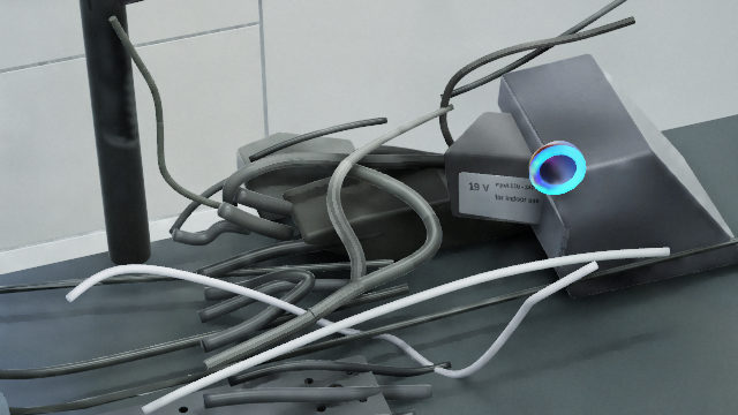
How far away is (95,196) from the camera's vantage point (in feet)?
8.087

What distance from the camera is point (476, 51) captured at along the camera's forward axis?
2492mm

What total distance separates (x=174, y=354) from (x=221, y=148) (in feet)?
2.639

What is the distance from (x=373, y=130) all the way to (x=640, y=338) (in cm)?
85.7

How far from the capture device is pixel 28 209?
2452mm

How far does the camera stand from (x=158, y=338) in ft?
5.558

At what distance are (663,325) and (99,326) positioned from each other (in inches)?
13.50

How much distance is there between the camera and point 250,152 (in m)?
1.759

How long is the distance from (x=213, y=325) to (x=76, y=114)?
2.414ft

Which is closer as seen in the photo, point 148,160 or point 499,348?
point 499,348

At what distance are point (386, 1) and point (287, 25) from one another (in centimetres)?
9.0

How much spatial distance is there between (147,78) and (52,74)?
0.739 metres

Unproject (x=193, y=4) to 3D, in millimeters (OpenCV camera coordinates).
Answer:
(-149, -173, 2370)

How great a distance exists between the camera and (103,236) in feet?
8.184

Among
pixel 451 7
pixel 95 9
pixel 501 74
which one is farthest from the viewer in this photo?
pixel 451 7

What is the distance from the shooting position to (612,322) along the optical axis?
5.566 ft

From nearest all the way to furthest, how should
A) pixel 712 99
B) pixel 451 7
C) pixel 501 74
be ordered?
1. pixel 501 74
2. pixel 451 7
3. pixel 712 99

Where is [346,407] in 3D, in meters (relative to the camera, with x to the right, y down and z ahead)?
(-0.013, 0.116, 1.624)

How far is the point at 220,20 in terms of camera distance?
2389mm

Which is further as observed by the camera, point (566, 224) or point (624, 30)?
point (624, 30)

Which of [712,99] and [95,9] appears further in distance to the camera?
[712,99]

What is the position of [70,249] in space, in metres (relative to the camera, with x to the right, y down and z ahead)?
(-0.266, 0.038, 2.492)

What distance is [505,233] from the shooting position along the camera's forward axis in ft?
5.773
